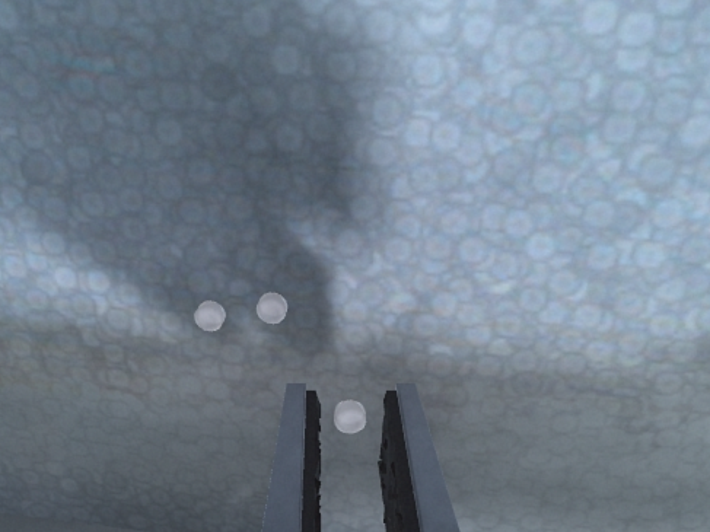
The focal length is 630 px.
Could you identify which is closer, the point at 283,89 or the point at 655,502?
the point at 283,89

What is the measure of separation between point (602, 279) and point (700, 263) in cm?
1.9

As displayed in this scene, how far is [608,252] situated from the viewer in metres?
0.140

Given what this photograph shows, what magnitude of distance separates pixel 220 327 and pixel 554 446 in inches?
3.58

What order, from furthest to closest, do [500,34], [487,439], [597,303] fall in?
[487,439]
[597,303]
[500,34]

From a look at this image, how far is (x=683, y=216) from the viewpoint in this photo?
0.134m

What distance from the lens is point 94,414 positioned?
0.176 m

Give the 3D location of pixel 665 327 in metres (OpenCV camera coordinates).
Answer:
(0.070, 0.014, 0.146)

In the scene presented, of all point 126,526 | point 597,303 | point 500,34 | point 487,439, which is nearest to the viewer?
point 500,34

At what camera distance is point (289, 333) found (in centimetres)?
15.7

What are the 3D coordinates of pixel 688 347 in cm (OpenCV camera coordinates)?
(7.6, 1.9, 14.7)

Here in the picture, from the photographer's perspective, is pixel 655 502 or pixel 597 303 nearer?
pixel 597 303

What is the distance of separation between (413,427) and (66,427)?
117 mm

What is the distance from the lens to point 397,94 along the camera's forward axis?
0.434ft

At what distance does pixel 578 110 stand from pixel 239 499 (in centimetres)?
14.0

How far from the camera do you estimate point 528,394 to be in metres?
0.157

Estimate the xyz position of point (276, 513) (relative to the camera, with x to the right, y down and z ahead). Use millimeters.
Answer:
(-12, 38, 96)

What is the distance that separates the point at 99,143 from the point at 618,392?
0.135m

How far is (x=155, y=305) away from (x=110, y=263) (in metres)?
0.015

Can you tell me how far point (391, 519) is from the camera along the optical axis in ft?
0.371

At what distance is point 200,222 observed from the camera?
0.485ft

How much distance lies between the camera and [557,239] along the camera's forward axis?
0.141 m

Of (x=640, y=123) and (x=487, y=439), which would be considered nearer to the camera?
(x=640, y=123)
